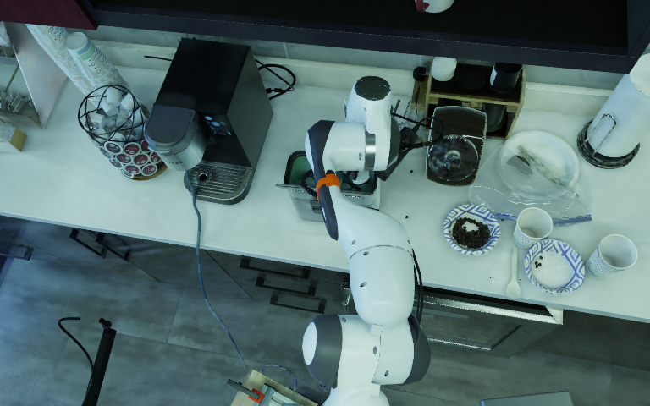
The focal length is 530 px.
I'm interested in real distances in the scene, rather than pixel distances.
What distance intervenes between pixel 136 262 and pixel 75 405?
2.475 ft

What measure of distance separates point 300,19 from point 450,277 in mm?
803

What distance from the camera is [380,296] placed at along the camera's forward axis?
0.82m

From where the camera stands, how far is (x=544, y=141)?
1578 millimetres

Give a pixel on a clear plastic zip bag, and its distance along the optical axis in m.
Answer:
(504,170), 1.512 m

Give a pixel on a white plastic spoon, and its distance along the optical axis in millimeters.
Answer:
(513,293), 1415 millimeters

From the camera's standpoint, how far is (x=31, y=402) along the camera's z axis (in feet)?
7.53

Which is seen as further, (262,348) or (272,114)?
(262,348)

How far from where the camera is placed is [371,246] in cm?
86.4

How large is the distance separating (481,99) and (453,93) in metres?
0.08

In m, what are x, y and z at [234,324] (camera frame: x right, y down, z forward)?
(-0.399, 0.533, 2.337)

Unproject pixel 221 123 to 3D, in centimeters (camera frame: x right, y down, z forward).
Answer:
(-27.2, -20.8, 139.8)

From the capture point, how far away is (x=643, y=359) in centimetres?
182.2

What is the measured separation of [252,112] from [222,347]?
1.19 m

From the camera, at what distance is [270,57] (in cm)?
169.2

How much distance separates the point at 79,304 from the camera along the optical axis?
8.042 feet

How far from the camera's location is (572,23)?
0.96 m

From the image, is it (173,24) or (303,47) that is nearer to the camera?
(173,24)

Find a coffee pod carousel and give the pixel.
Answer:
(139, 165)

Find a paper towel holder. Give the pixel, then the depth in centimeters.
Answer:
[581,145], 153.8 centimeters

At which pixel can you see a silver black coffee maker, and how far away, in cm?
(226, 124), 139.6 cm

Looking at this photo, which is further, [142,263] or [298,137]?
[142,263]
